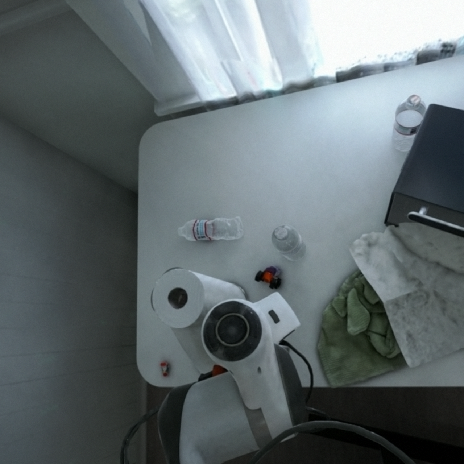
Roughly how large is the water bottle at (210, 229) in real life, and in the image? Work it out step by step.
Actual span ≈ 18.7 cm
Opposite edges: (178, 232), (243, 227)
Span in pixels = √((243 - 178)² + (232 - 227)²) = 65 px
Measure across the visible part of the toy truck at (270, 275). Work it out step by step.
Actual span ≈ 6.5 cm
Opposite edges: (259, 270), (281, 281)
Span in pixels = √((281 - 259)² + (281 - 270)²) = 25 px
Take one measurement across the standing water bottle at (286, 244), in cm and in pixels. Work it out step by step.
Actual span ≈ 6.1 cm
Opposite edges: (279, 252), (298, 233)
Span in pixels = √((298 - 279)² + (252 - 233)²) = 27 px
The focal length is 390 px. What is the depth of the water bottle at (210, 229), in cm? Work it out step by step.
Distance = focal length · actual span / span in pixels = 390 · 18.7 / 65 = 112.2 cm
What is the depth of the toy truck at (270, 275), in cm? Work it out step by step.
Distance = focal length · actual span / span in pixels = 390 · 6.5 / 25 = 101.4 cm
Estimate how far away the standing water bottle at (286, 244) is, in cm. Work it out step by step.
Distance = focal length · actual span / span in pixels = 390 · 6.1 / 27 = 88.1 cm
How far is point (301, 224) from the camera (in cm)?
102.4
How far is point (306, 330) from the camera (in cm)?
96.1
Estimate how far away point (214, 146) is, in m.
1.16
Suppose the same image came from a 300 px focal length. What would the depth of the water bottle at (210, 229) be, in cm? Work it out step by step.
Distance = focal length · actual span / span in pixels = 300 · 18.7 / 65 = 86.3 cm
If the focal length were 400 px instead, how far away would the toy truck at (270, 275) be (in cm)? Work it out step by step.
Distance = focal length · actual span / span in pixels = 400 · 6.5 / 25 = 104.0 cm
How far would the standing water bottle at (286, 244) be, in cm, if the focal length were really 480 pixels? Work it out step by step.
Distance = focal length · actual span / span in pixels = 480 · 6.1 / 27 = 108.4 cm
